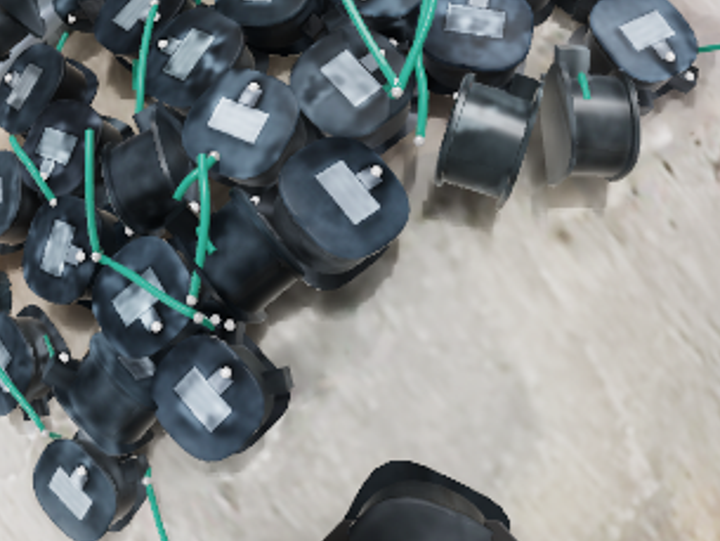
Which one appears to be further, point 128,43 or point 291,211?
point 128,43

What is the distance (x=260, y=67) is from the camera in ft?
0.565

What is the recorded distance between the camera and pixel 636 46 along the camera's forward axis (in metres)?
0.138

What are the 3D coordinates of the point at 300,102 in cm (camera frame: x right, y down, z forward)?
(-1.7, -4.8, 14.8)

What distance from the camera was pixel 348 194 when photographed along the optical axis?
13.9cm

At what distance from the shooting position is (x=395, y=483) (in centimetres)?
10.8

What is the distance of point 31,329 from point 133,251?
0.183 feet

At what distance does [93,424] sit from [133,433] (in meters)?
0.013

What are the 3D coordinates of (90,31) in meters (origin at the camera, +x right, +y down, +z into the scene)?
(-0.108, -0.098, 0.184)

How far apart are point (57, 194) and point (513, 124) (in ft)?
0.460

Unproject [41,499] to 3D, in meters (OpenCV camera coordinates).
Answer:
(-0.111, 0.072, 0.149)

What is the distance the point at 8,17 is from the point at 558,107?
7.56 inches

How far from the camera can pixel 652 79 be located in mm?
137

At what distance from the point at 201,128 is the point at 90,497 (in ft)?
0.389

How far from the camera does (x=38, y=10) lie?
0.584ft

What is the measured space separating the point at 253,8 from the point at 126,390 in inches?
4.71

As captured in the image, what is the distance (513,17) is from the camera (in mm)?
143

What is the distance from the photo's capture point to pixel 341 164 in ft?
0.464

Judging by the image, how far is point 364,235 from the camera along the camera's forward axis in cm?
13.7

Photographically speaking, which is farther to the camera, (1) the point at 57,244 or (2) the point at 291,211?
(1) the point at 57,244
